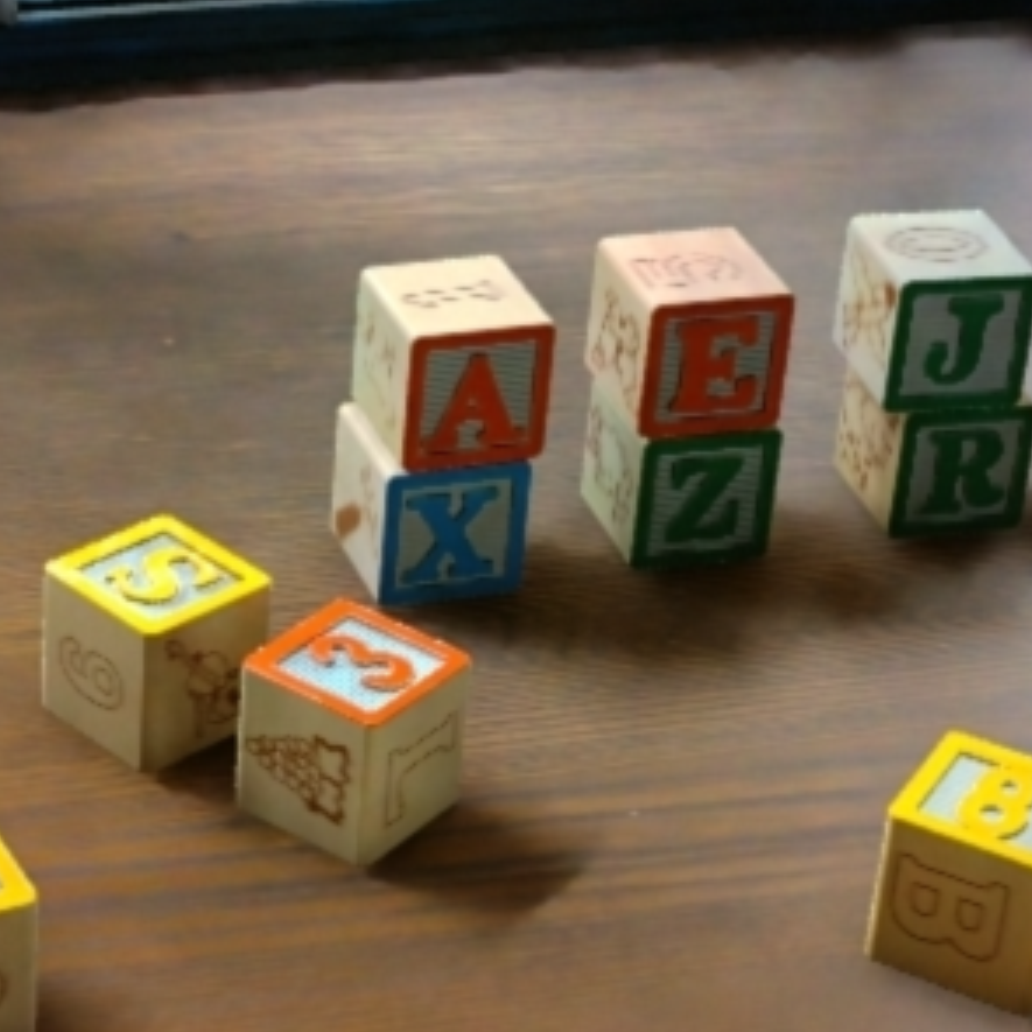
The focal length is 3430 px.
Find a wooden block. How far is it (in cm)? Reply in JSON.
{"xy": [173, 620], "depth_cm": 60.7}
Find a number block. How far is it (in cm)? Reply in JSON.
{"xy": [344, 732], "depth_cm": 58.6}
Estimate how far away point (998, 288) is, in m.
0.677
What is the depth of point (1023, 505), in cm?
70.6
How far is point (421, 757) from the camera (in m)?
0.598
